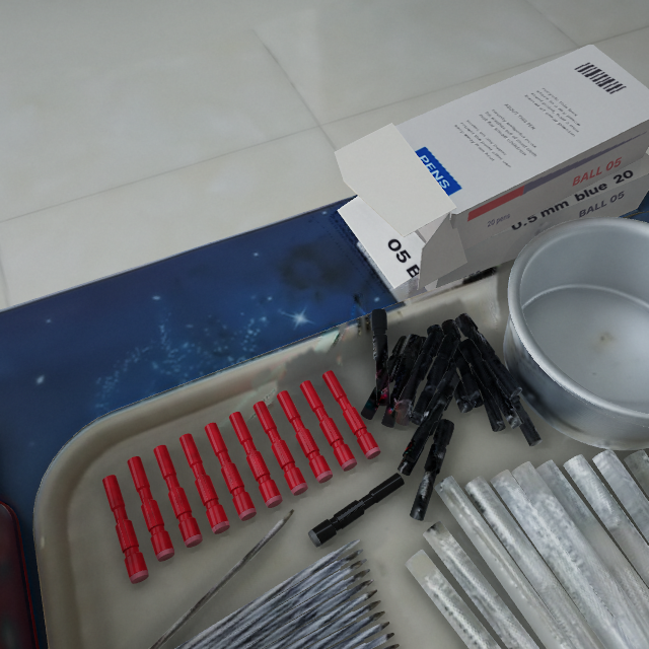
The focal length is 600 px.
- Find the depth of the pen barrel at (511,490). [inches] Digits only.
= 10.3
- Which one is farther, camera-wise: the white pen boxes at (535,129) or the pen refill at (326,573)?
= white pen boxes
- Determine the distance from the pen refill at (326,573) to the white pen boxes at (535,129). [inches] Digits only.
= 9.3
